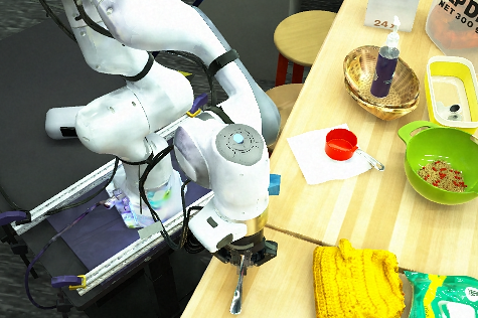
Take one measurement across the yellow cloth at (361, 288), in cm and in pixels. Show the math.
Physical size ~ 16.9 cm
Edge pixels: (314, 291), (402, 286)
Size in pixels = sqrt((402 - 314)**2 + (291 - 286)**2) = 88 px
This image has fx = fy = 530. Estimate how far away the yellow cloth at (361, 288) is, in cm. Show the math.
Depth = focal length * physical size / size in pixels = 530 * 16.9 / 88 = 101.8 cm
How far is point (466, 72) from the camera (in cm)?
136.2
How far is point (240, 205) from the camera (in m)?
0.798
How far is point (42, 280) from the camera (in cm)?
214.5
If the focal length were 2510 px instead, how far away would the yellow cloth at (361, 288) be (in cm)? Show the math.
Depth = focal length * physical size / size in pixels = 2510 * 16.9 / 88 = 482.0 cm
